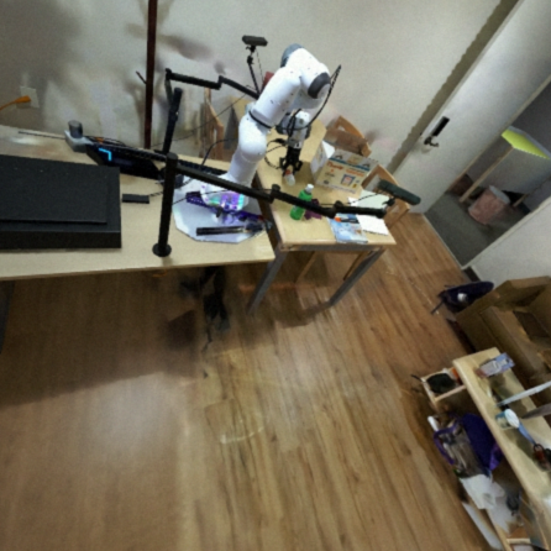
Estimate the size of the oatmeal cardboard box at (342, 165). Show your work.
Actual size ≈ 35.4 cm
Edges: (334, 188), (354, 134)
Size in pixels = √((354 − 334)² + (188 − 134)²) = 58 px
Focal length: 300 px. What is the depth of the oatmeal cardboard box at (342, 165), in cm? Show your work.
Depth = focal length × actual size ÷ size in pixels = 300 × 35.4 ÷ 58 = 183.1 cm
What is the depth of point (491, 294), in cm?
254.3
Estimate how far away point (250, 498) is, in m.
1.403
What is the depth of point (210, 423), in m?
1.522
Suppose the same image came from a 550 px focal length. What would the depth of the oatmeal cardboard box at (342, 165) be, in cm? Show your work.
Depth = focal length × actual size ÷ size in pixels = 550 × 35.4 ÷ 58 = 335.7 cm
